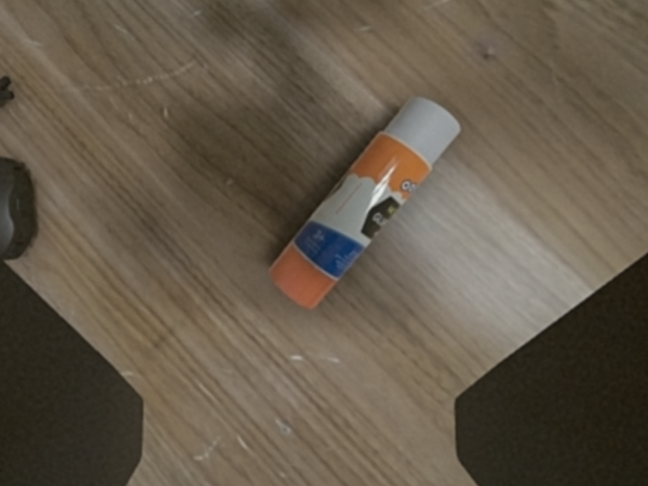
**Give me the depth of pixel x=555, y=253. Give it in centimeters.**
Looks like 16.1 centimeters.

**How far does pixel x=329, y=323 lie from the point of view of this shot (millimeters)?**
I'd estimate 169 millimeters.

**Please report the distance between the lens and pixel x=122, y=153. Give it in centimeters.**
It's roughly 16.4 centimeters from the lens.

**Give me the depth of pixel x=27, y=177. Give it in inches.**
It's 6.5 inches away.

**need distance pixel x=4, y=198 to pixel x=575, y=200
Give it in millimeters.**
Estimated: 278 millimeters.

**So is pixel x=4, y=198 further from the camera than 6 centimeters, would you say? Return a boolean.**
true

